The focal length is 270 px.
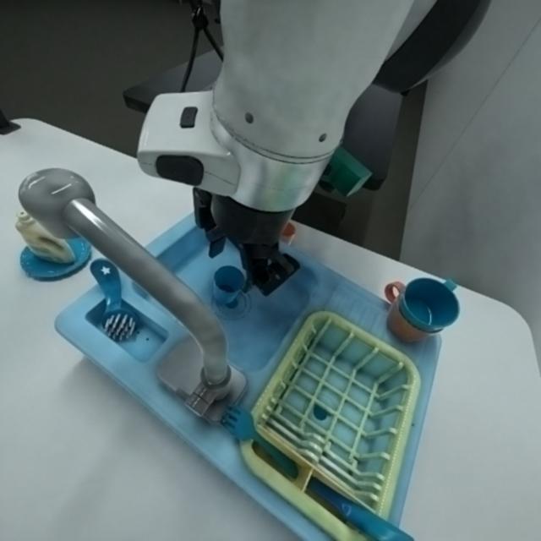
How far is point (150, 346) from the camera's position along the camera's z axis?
0.324 metres

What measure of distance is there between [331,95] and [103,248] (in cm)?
14.0

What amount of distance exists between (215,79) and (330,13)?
2.425 ft

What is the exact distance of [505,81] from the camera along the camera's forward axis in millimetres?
1088

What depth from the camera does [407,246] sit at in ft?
4.784

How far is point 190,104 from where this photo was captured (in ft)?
0.618

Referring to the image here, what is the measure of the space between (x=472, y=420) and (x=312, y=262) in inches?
12.62

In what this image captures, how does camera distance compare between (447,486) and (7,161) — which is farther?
(7,161)

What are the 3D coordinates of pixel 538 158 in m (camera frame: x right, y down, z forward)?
(0.672, -0.281, 0.690)

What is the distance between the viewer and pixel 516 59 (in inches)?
42.20

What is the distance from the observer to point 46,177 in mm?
145

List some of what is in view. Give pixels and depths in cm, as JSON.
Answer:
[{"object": "blue toy fork", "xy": [242, 428], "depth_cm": 24.5}, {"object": "blue small cup", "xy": [230, 281], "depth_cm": 40.5}, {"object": "blue toy utensil", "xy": [375, 525], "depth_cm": 21.8}, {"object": "grey toy faucet", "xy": [49, 206], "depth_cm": 14.1}, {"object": "yellow dish rack", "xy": [275, 480], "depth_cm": 23.3}, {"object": "blue brush", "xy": [120, 318], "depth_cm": 31.7}]

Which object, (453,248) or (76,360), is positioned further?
(453,248)

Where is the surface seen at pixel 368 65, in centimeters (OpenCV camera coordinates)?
(4.4, -9.3, 12.5)

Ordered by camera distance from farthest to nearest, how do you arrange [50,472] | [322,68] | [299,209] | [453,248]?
[299,209]
[453,248]
[50,472]
[322,68]

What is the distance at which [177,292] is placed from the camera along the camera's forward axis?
0.151 metres

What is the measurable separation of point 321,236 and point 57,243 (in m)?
0.453

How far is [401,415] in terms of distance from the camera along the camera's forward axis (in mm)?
279
